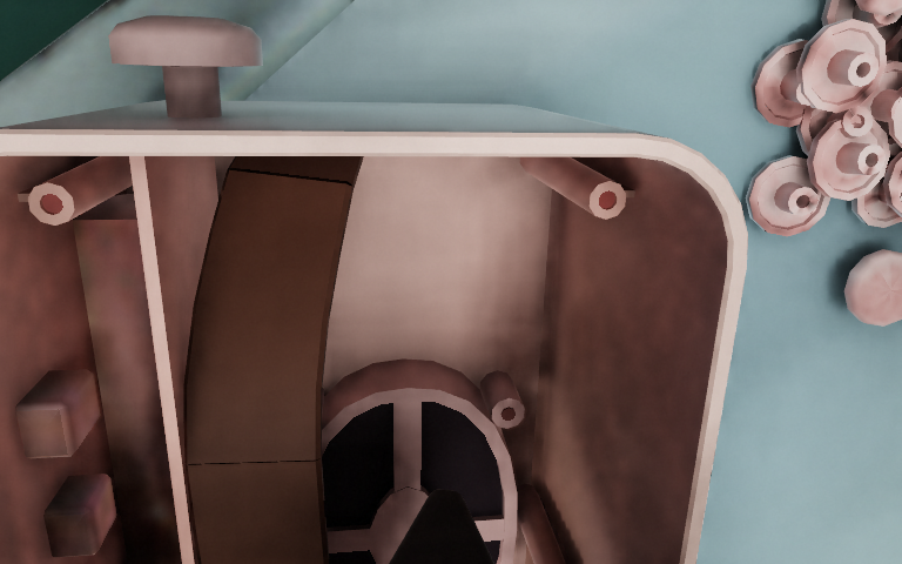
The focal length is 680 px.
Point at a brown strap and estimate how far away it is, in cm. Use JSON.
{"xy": [268, 266], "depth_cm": 9.4}
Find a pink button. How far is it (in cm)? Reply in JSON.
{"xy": [796, 197], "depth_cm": 12.9}
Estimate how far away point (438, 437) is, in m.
0.130
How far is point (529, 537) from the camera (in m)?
0.134
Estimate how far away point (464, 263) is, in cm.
12.9
